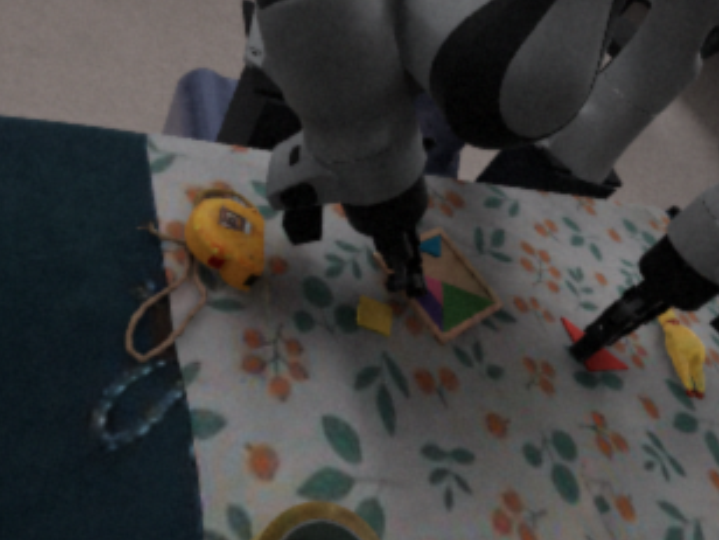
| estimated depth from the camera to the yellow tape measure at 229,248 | 50 cm |
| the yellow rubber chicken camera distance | 75 cm |
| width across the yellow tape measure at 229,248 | 8 cm |
